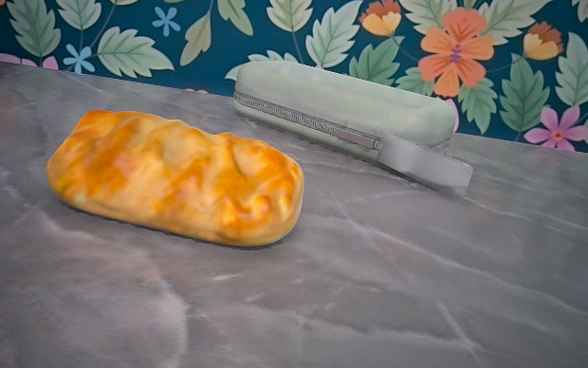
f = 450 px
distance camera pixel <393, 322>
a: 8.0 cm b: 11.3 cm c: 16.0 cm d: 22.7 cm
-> c
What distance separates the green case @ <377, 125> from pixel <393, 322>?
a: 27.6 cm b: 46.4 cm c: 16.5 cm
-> c
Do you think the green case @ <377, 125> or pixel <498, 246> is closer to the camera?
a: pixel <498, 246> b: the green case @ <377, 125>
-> a
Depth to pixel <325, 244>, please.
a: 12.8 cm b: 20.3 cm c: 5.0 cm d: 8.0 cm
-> b
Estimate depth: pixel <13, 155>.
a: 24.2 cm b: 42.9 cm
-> a
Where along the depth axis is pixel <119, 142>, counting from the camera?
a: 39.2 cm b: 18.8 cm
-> b
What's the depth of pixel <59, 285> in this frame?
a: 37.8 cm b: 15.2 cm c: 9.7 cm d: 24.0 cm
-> b
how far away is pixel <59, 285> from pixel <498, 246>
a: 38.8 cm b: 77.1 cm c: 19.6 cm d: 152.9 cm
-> c
